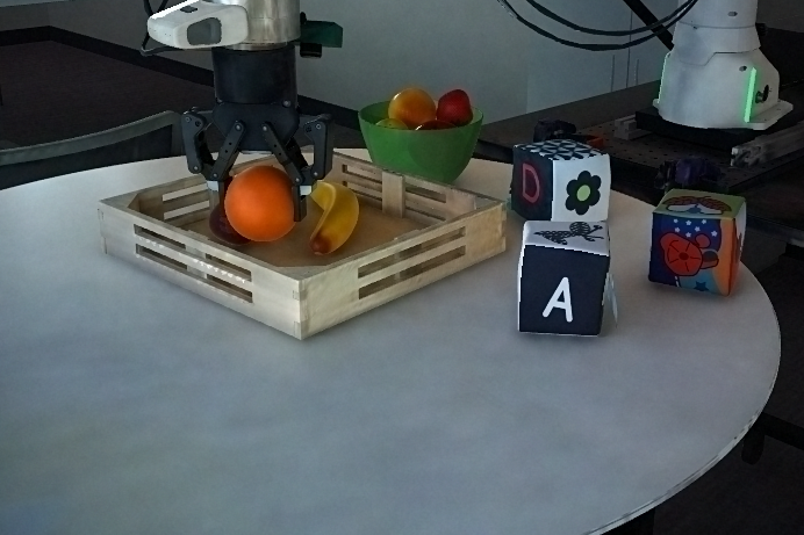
What's the minimum gripper opening that fits around the toy cube located at column 571, row 288? [cm] Digits only.
Answer:
8.3
What is the direct line distance between the toy cube located at column 571, row 288 and the patterned toy block located at column 574, row 190? [cm] Digits only.
Answer:
26.8
Please work out how wide the orange fruit located at column 253, row 207 is. [cm] Digits only.
Answer:
6.4
The patterned toy block located at column 574, row 190 is how far from the camera? [cm] Digits only.
Answer:
117.9
